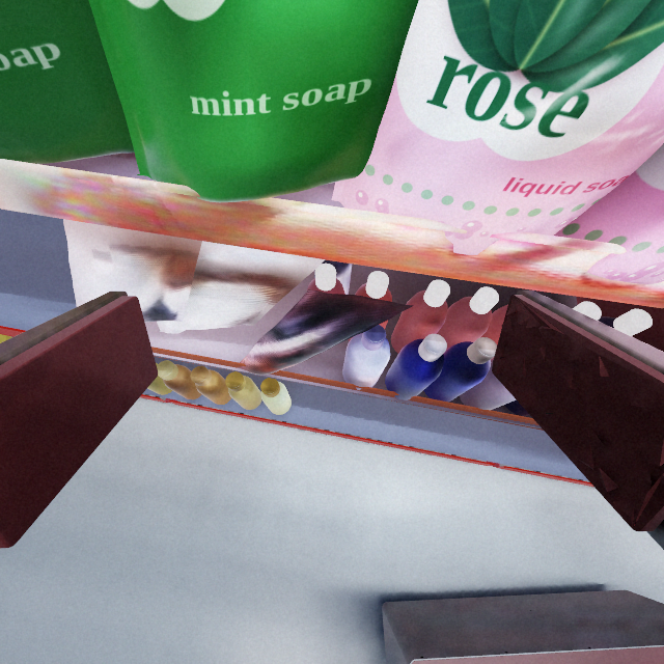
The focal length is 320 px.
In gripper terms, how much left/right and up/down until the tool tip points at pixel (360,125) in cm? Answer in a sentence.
For a straight-on approach to pixel (360,125), shift the end effector 2.1 cm to the right and 6.2 cm up.
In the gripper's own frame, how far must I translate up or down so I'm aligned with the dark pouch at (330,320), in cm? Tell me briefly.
Move the gripper 10.7 cm down.
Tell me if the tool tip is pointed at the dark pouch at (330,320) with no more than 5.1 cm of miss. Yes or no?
no
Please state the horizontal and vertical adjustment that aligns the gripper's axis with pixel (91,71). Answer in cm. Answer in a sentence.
The gripper should go 13.1 cm to the left and 9.2 cm up.
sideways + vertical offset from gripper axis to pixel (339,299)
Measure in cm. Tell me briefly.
Move 1.7 cm to the right and 7.5 cm down.
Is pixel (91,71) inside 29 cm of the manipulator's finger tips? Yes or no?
yes
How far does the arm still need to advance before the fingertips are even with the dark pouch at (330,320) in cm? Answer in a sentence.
The forward offset of the dark pouch at (330,320) from the gripper's fingertips along the gripper's axis is 26.0 cm.
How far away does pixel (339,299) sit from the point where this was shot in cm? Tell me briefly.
Measured from the camera, pixel (339,299) is 32.6 cm away.
